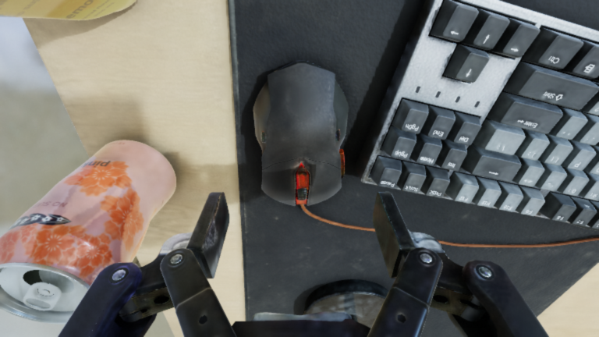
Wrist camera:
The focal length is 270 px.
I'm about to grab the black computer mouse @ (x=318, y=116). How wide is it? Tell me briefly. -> roughly 6.5 cm
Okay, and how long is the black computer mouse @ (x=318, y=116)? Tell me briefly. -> It's 10.8 cm long.
